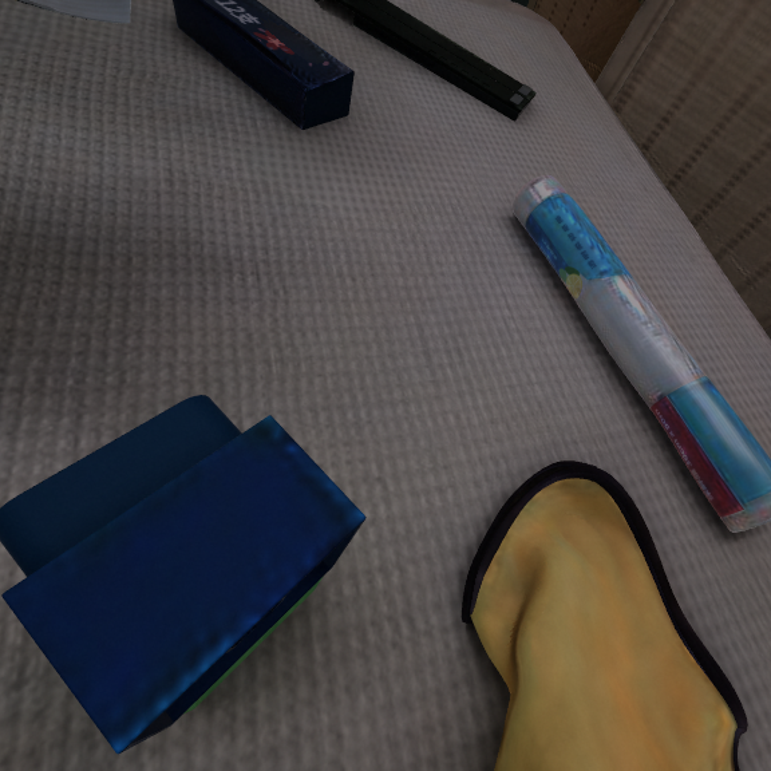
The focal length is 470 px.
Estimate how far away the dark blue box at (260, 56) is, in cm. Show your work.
True size ~ 6.4 cm
Endpoints: (243, 81), (286, 22)
Size in pixels = sqrt((286 - 243)**2 + (81 - 22)**2) = 73 px
Depth = focal length * true size / size in pixels = 470 * 6.4 / 73 = 41.2 cm
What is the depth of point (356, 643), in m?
0.22
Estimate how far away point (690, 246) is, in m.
0.50
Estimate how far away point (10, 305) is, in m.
0.25
